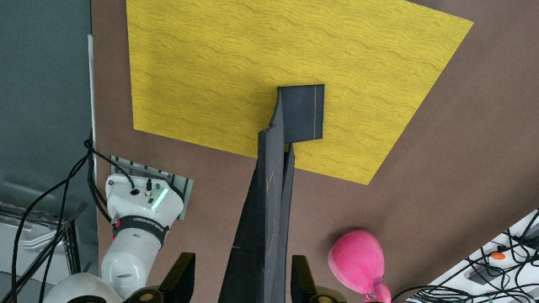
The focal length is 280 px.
The fingertips would draw level with point (276, 21) after a forward move of thirty-one centimetres.
Relative to the camera, point (210, 58) sits at a depth of forty-nine centimetres.
Getting the fingertips onto point (217, 1) requires moving six centimetres left, twenty-eight centimetres up and thirty centimetres forward.
The alignment correction needed for point (276, 21) in the end effector's frame is three centimetres right and twenty-five centimetres up.
In image space, the end effector points at point (210, 58) after moving up.
